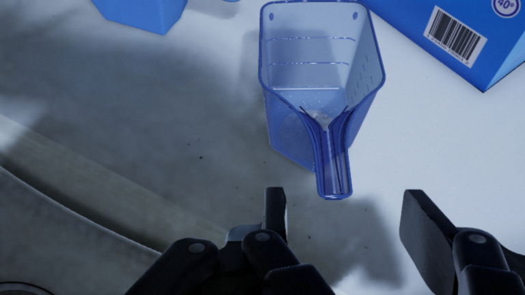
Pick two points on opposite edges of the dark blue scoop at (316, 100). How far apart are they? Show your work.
Real size ≈ 5.8 cm
Edge pixels: (263, 100), (373, 100)
Size in the image = 373 - 263 = 110 px
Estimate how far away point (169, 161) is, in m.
0.27
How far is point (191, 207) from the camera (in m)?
0.26
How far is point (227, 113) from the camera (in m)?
0.29
